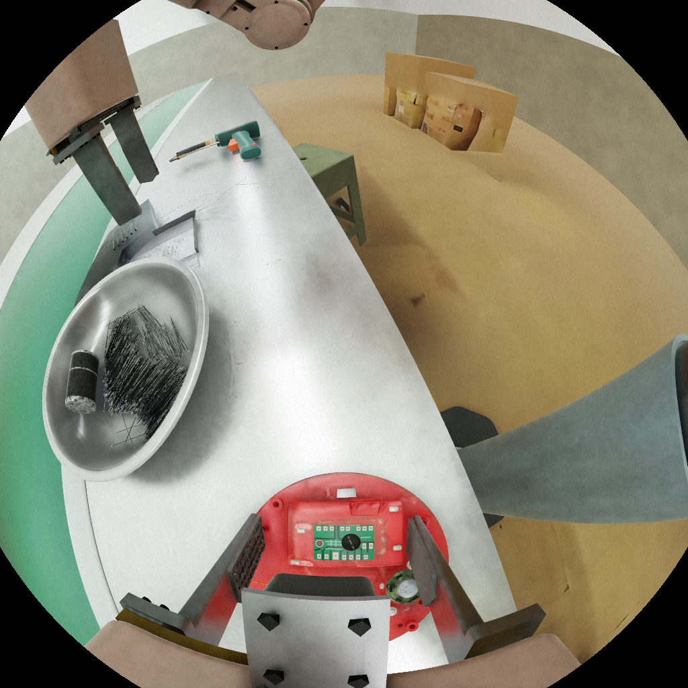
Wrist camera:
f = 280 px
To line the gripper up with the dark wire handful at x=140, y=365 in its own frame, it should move 162 millimetres left and 94 millimetres up.
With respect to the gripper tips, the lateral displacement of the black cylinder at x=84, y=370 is 217 millimetres left.
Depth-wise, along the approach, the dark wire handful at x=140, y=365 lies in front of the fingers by 50 millimetres.
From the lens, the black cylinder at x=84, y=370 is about 160 millimetres away.
